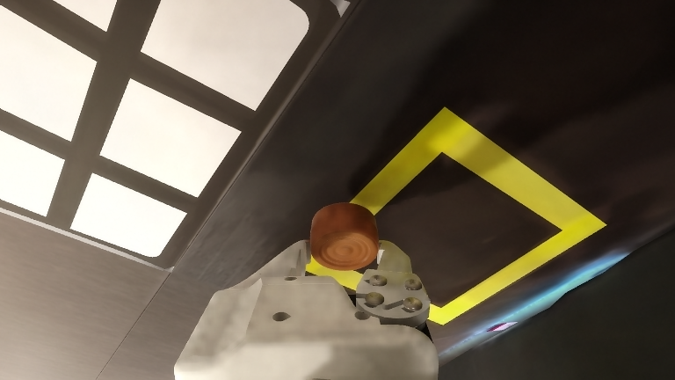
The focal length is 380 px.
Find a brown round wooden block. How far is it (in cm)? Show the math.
Location: (331, 237)
Edges: (310, 236), (377, 236)
Size in the image = 377 - 310 = 67 px
Real size ≈ 3.1 cm
Distance = focal length × real size / size in the image = 380 × 3.1 / 67 = 17.6 cm
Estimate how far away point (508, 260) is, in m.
0.24
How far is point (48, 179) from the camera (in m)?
0.20
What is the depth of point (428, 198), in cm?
20.3
